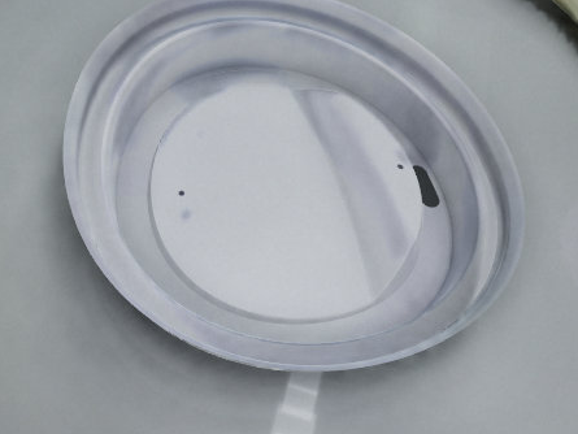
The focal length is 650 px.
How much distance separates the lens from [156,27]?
152mm

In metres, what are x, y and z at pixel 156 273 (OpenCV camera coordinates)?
(-0.028, 0.012, 0.136)

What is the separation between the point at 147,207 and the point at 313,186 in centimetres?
3.8

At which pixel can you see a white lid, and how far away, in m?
[299, 139], 0.157 m

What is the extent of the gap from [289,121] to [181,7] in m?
0.04

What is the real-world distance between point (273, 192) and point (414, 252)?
33 millimetres

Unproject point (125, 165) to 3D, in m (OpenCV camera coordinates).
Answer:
(-0.038, -0.012, 0.148)

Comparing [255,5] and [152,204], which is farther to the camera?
[255,5]

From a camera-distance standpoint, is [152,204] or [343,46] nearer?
[152,204]

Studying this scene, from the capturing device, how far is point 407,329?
12.9 cm

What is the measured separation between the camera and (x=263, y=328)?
0.440ft

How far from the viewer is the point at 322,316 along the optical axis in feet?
0.45

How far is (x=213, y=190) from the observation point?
5.71 inches

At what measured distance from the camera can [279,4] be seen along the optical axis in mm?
162

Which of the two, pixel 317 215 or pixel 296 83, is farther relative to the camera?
pixel 296 83

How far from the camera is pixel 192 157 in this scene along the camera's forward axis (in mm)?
149

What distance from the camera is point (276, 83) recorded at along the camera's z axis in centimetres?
16.9

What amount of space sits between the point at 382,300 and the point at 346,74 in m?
0.06
